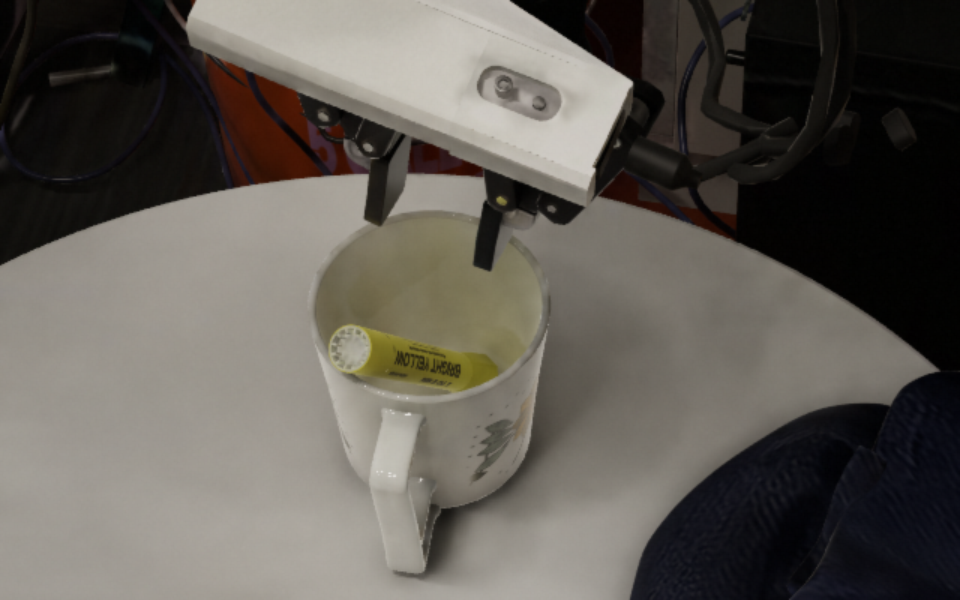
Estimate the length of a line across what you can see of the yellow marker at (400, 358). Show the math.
True span ≈ 1.7 cm
Edge pixels: (396, 380), (404, 337)
Span in pixels = √((404 − 396)² + (380 − 337)²) = 44 px
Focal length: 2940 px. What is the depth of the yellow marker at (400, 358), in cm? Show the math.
Distance from the camera = focal length × true span ÷ span in pixels = 2940 × 1.7 ÷ 44 = 113.6 cm
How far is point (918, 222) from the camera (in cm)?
181.0
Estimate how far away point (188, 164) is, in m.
2.277
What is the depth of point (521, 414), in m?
1.156
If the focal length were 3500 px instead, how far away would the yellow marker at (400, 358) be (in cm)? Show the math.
Distance from the camera = focal length × true span ÷ span in pixels = 3500 × 1.7 ÷ 44 = 135.2 cm
